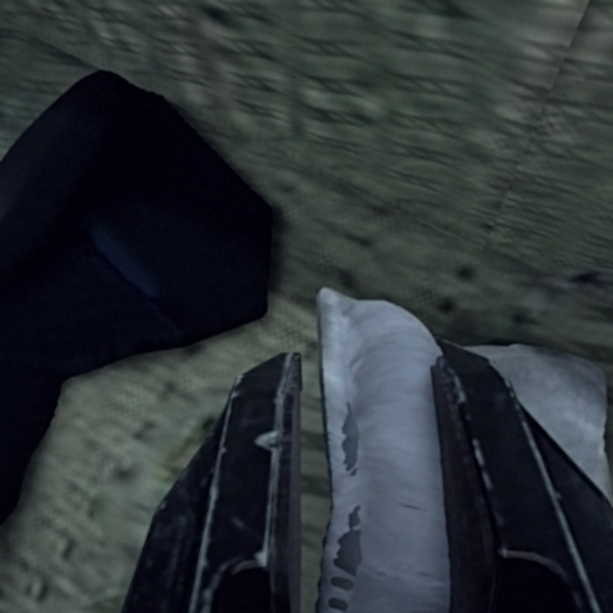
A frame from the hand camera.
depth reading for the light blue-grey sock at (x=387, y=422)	9 centimeters
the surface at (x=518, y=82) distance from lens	12 centimeters
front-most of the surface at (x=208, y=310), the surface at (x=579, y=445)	The surface at (x=579, y=445)
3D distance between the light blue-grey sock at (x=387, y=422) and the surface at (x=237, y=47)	10 centimeters
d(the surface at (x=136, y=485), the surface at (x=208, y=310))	4 centimeters
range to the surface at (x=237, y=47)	15 centimeters
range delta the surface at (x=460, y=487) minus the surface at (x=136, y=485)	-9 centimeters
